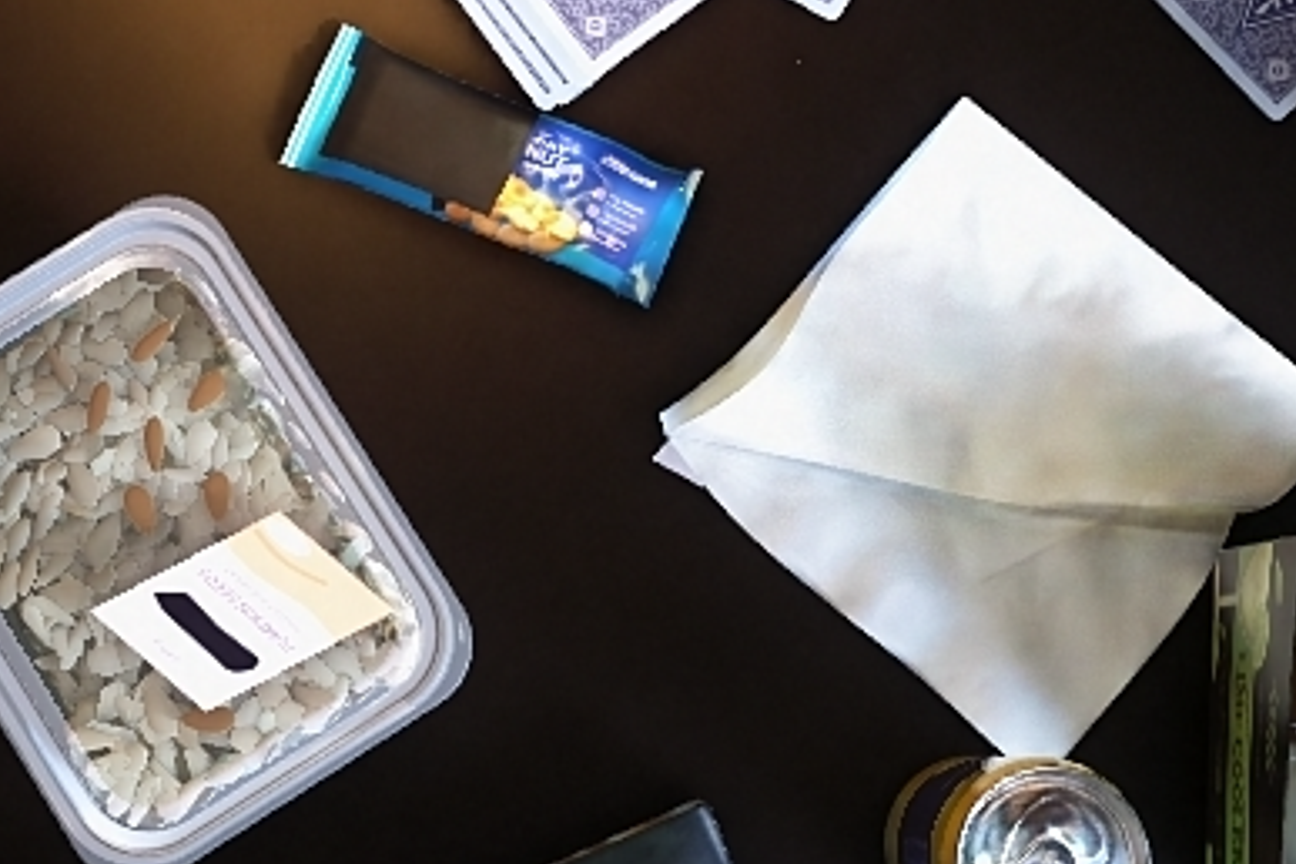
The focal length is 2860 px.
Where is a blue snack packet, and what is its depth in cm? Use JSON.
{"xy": [437, 125], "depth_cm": 95.0}
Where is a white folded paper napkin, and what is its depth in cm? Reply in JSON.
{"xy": [962, 349], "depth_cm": 94.7}
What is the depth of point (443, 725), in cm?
93.1
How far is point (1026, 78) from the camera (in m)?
0.97
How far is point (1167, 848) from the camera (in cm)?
92.8
